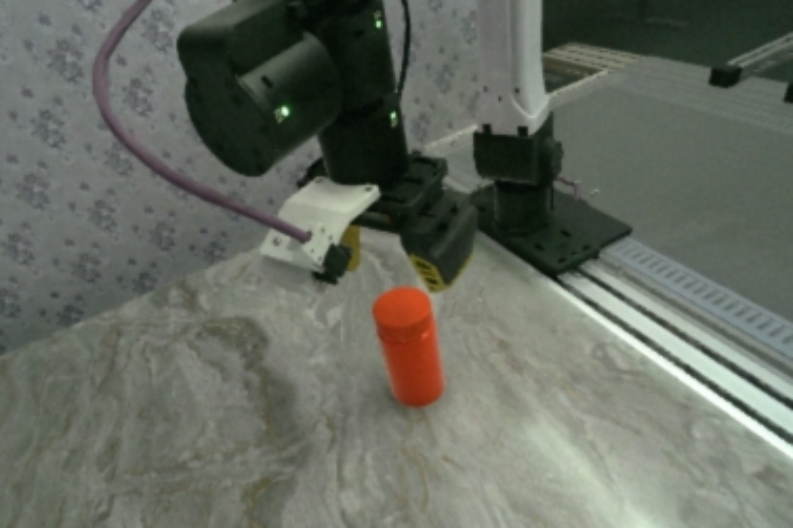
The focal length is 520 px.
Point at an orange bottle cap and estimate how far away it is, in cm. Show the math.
Position in the image: (409, 303)
Edges: (374, 321), (430, 307)
Size in pixels = sqrt((430 - 374)^2 + (321 - 307)^2) = 58 px
Real size ≈ 4.8 cm
Depth = focal length * real size / size in pixels = 520 * 4.8 / 58 = 43.0 cm
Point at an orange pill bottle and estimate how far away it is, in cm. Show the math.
Position in the image: (411, 369)
Edges: (387, 371), (441, 359)
Size in pixels = sqrt((441 - 387)^2 + (371 - 359)^2) = 55 px
Real size ≈ 5.1 cm
Depth = focal length * real size / size in pixels = 520 * 5.1 / 55 = 48.2 cm
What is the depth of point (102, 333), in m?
0.679
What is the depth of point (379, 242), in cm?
70.8
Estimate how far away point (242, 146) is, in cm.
25.4
